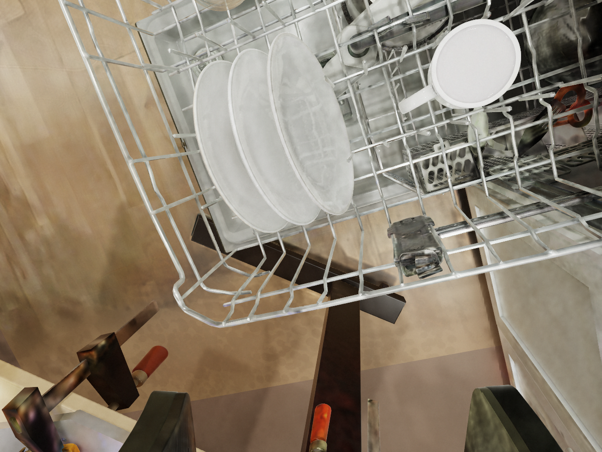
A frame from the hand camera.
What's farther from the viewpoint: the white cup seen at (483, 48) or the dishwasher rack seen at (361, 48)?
The dishwasher rack.
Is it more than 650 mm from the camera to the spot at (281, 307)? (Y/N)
Y.
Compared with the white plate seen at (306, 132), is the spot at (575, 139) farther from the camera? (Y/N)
Y.
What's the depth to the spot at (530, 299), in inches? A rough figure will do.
~28 in.
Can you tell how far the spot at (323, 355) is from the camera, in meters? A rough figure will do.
~0.71 m.
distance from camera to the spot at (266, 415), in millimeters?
~1373 mm.
